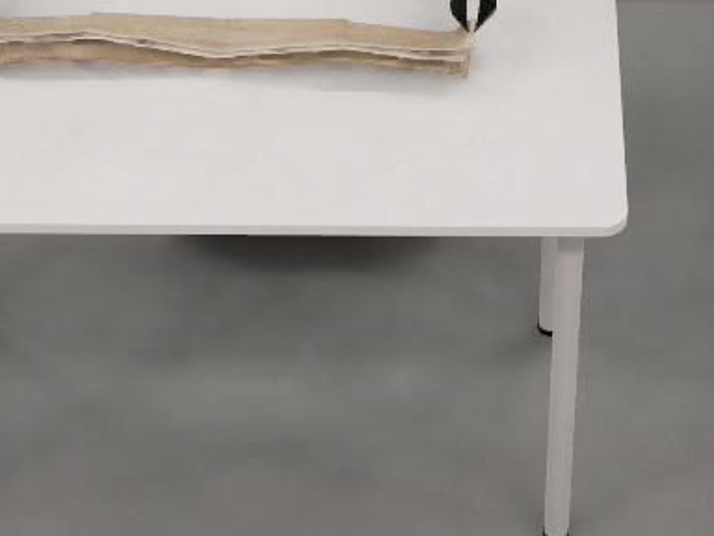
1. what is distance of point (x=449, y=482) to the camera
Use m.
4.93 m
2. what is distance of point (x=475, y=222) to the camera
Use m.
4.25 m
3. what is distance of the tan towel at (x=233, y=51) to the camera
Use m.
4.47 m
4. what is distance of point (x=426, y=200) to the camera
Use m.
4.29 m
